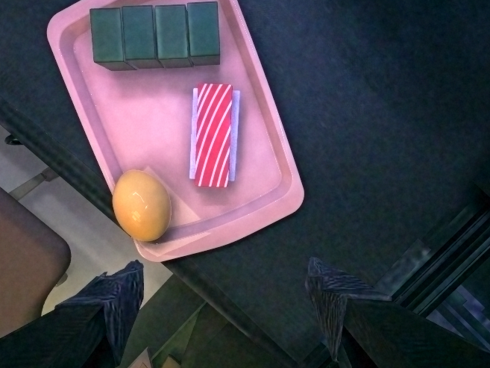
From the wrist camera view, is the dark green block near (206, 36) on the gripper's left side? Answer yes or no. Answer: yes
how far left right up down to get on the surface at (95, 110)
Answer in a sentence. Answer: To face the surface at (95, 110) head-on, the hand should translate 10.6 cm to the left and 2.1 cm up.
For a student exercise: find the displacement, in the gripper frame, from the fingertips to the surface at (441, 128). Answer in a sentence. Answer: The three-part move needed to put the fingertips on the surface at (441, 128) is 18.8 cm to the right, 0.4 cm up and 15.8 cm forward.
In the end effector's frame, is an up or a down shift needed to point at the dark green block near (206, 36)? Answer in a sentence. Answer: In the gripper's own frame, pointing straight at the dark green block near (206, 36) requires the gripper to move up.
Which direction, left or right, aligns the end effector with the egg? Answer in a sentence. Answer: Relative to my fingers, the egg is on my left.
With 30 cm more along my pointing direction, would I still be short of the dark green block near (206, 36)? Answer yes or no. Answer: no
